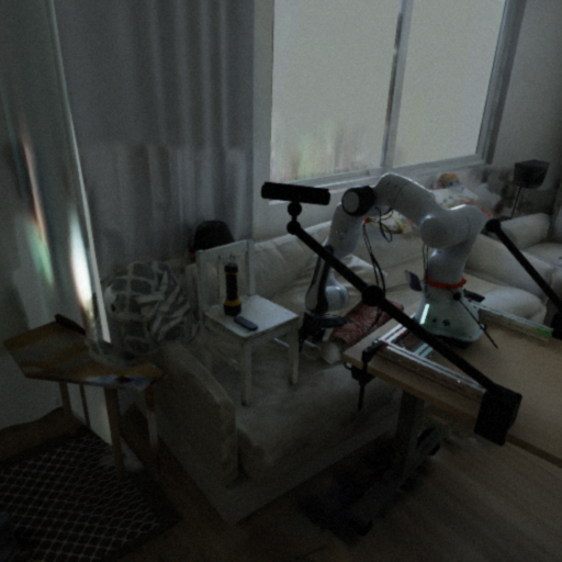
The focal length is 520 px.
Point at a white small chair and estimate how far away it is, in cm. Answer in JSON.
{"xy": [253, 310], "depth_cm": 202.8}
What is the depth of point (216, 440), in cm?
171.6
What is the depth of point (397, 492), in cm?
209.2
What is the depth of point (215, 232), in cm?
229.9
